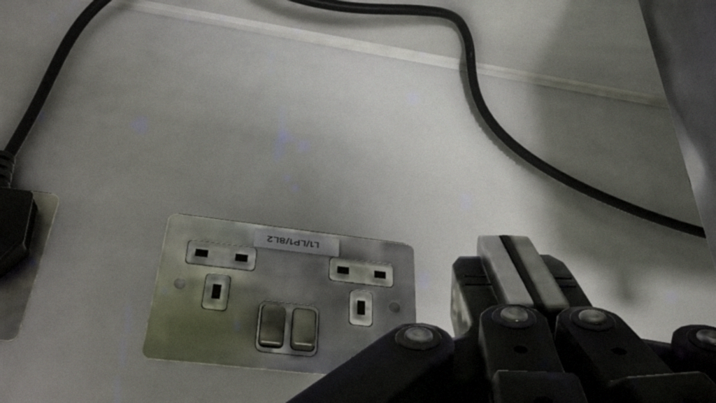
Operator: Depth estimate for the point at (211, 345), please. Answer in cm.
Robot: Approximately 34.7 cm.
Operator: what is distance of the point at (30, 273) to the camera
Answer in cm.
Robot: I'd say 34.5 cm.
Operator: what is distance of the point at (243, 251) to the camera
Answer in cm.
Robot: Roughly 37.9 cm from the viewpoint.
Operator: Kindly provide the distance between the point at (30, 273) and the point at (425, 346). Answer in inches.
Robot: Roughly 11.7 in.
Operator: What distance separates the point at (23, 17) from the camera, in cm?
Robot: It's about 43.5 cm away.
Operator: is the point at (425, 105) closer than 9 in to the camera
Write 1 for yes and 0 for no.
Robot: 0
